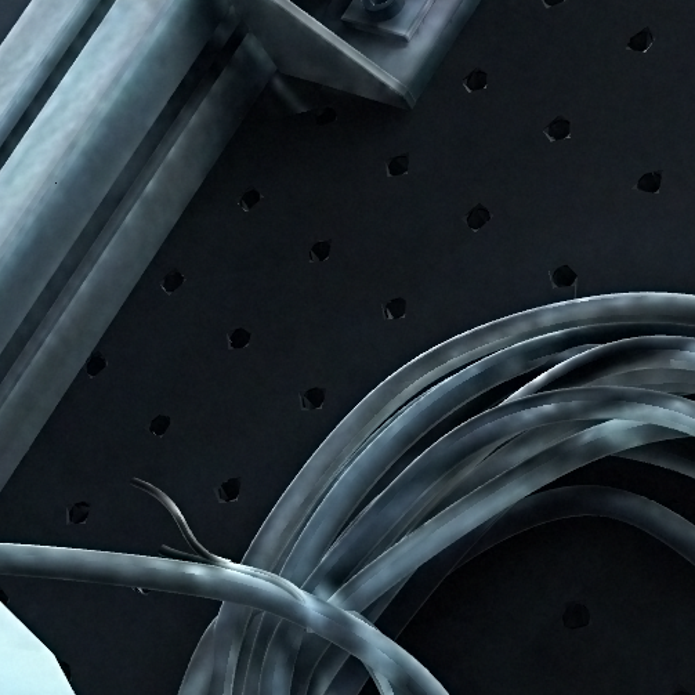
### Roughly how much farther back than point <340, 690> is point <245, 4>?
67 mm.

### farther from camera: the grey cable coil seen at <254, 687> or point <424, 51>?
Point <424, 51>.

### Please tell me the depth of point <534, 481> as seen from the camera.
295 mm.

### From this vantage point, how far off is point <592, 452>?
295 mm.

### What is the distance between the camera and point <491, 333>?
319 mm.

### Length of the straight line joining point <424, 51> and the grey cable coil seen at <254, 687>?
151 mm.

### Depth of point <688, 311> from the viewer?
308 mm.

